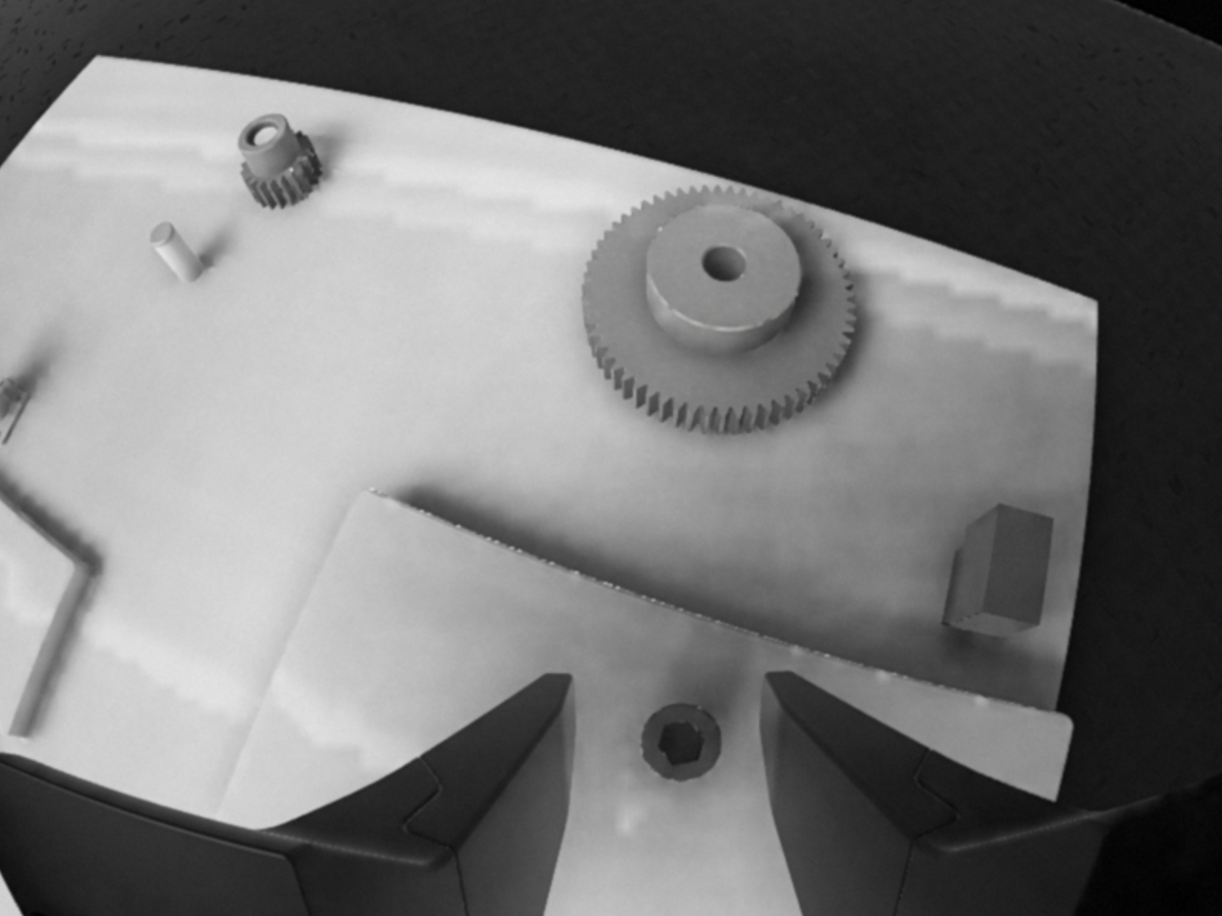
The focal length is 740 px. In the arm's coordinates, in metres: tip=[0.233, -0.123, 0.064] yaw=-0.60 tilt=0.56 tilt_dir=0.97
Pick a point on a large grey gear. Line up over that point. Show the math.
Large grey gear: pixel (660, 317)
Spot straight below the gripper: (666, 707)
Error right in the picture ≈ 0.000 m
Error up in the picture ≈ 0.080 m
Picture right, in the arm's axes = (cos(yaw), sin(yaw)) = (cos(-0.60), sin(-0.60)) = (0.825, -0.565)
Picture up, in the arm's axes = (-sin(yaw), cos(yaw)) = (0.565, 0.825)
Move = error right × picture right + error up × picture up = 0.000 × (0.825, -0.565) + 0.080 × (0.565, 0.825) = (0.045, 0.066) m
Target = tip + move = (0.233, -0.123) + (0.045, 0.066) = (0.278, -0.057) m
Length of the move = √(0.045² + 0.066²) = 0.080 m
Lined up to begin with (within 0.02 m)? 0.080 ≥ 0.02, so no
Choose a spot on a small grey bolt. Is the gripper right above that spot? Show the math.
Small grey bolt: pixel (674, 735)
Spot straight below the gripper: (666, 707)
Error right in the picture ≈ 0.002 m
Error up in the picture ≈ -0.005 m
Picture right, in the arm's axes = (cos(yaw), sin(yaw)) = (cos(-0.60), sin(-0.60)) = (0.825, -0.565)
Picture up, in the arm's axes = (-sin(yaw), cos(yaw)) = (0.565, 0.825)
Move = error right × picture right + error up × picture up = 0.002 × (0.825, -0.565) + (-0.005) × (0.565, 0.825) = (-0.001, -0.005) m
Target = tip + move = (0.233, -0.123) + (-0.001, -0.005) = (0.232, -0.128) m
Length of the move = √((-0.001)² + (-0.005)²) = 0.005 m
Lined up (within 0.02 m)? 0.005 < 0.02, so yes
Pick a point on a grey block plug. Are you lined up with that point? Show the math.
Grey block plug: pixel (1010, 604)
Spot straight below the gripper: (666, 707)
Error right in the picture ≈ 0.062 m
Error up in the picture ≈ 0.014 m
Picture right, in the arm's axes = (cos(yaw), sin(yaw)) = (cos(-0.60), sin(-0.60)) = (0.825, -0.565)
Picture up, in the arm's axes = (-sin(yaw), cos(yaw)) = (0.565, 0.825)
Move = error right × picture right + error up × picture up = 0.062 × (0.825, -0.565) + 0.014 × (0.565, 0.825) = (0.059, -0.023) m
Target = tip + move = (0.233, -0.123) + (0.059, -0.023) = (0.292, -0.146) m
Length of the move = √(0.059² + (-0.023)²) = 0.063 m
Lined up (within 0.02 m)? 0.063 ≥ 0.02, so no
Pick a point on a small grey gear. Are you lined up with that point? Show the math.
Small grey gear: pixel (288, 171)
Spot straight below the gripper: (666, 707)
Error right in the picture ≈ -0.102 m
Error up in the picture ≈ 0.130 m
Picture right, in the arm's axes = (cos(yaw), sin(yaw)) = (cos(-0.60), sin(-0.60)) = (0.825, -0.565)
Picture up, in the arm's axes = (-sin(yaw), cos(yaw)) = (0.565, 0.825)
Move = error right × picture right + error up × picture up = -0.102 × (0.825, -0.565) + 0.130 × (0.565, 0.825) = (-0.011, 0.165) m
Target = tip + move = (0.233, -0.123) + (-0.011, 0.165) = (0.222, 0.042) m
Length of the move = √((-0.011)² + 0.165²) = 0.165 m
Lined up (within 0.02 m)? 0.165 ≥ 0.02, so no
